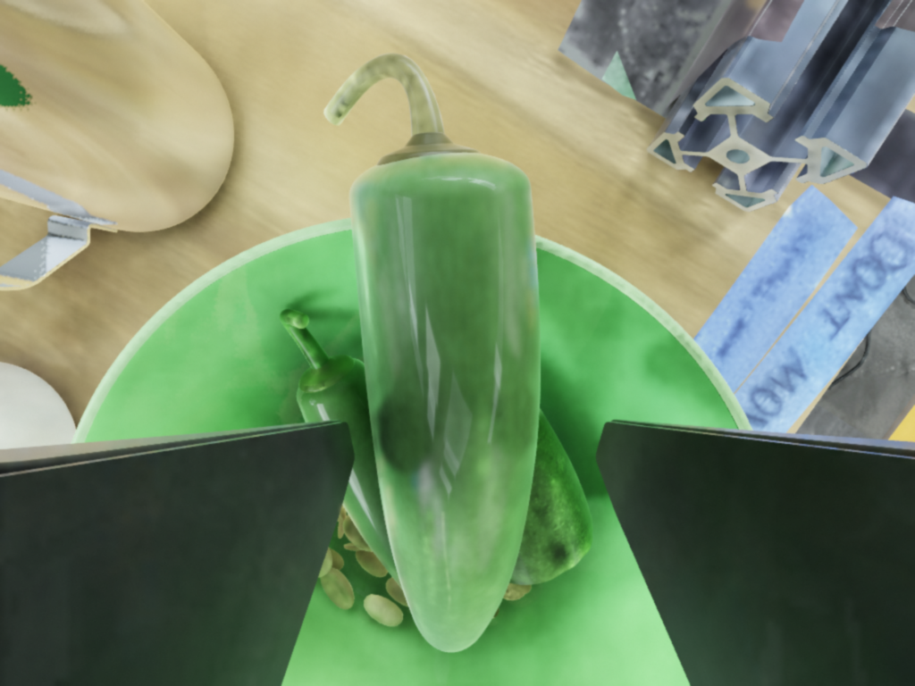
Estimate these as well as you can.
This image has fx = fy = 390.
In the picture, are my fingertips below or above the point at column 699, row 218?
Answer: Below
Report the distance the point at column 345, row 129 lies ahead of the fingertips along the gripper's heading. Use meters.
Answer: 0.11
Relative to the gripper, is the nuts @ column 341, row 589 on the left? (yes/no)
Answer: Yes
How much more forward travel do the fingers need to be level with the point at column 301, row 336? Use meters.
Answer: 0.03
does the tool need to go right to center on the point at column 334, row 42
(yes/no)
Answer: No
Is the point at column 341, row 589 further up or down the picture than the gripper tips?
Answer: Down
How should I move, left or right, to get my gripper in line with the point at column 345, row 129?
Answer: left
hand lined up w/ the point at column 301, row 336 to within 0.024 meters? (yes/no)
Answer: No
